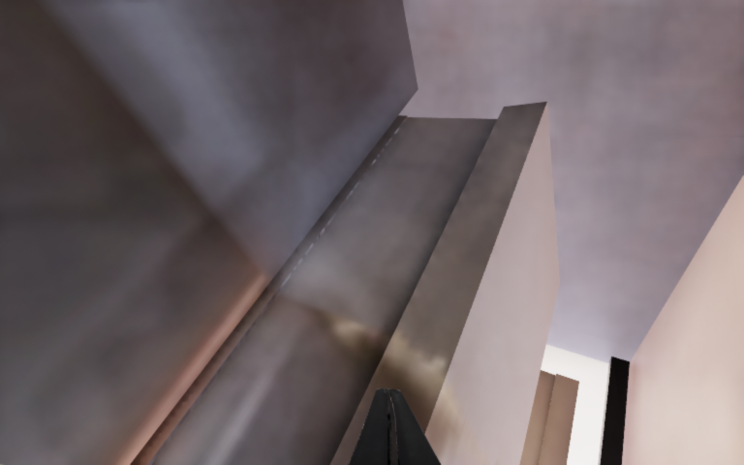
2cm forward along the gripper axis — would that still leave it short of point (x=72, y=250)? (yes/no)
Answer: yes
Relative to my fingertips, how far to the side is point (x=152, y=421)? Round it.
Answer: 10cm left
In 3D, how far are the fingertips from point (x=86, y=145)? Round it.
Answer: 13cm
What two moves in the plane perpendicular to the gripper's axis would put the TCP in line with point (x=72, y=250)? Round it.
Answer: 11cm left, 3cm up
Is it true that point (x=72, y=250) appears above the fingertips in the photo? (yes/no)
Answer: yes
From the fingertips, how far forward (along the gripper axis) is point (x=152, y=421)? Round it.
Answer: 4cm
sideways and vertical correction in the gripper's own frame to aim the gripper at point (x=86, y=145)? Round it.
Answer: 10cm left, 7cm up
